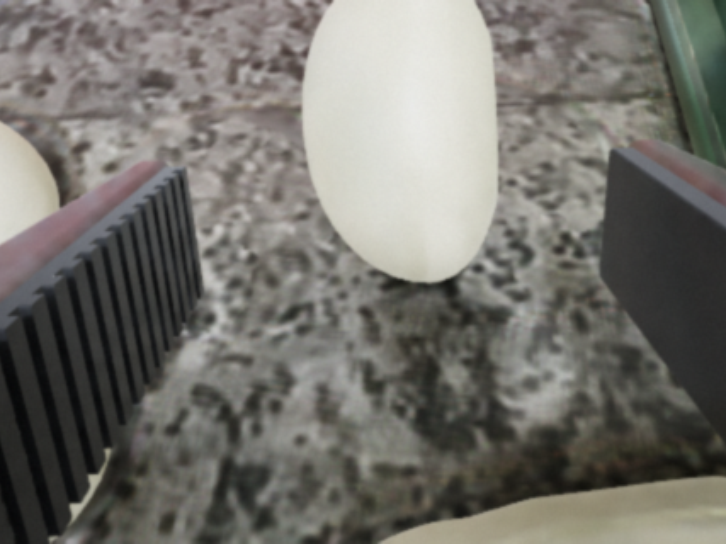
please estimate depth for the surface at (310, 332)
[cm] Number only. Answer: 16.0
dist the surface at (345, 509) to the dough ball at (390, 107)? [cm] Number only. Answer: 7.6
How far from the camera would you say the dough ball at (390, 107) is? [cm] Number only. Answer: 12.0
When you look at this picture and think about how far things are from the camera, which would you say is nearer, the surface at (476, 38) or the surface at (373, 396)? Answer: surface at (476, 38)
Where along the depth axis is the surface at (345, 509), counting from the camera? [cm] Number only. Answer: 13.6
Could you estimate how far the surface at (398, 293) is from the camera? [cm] Number only. Answer: 16.4
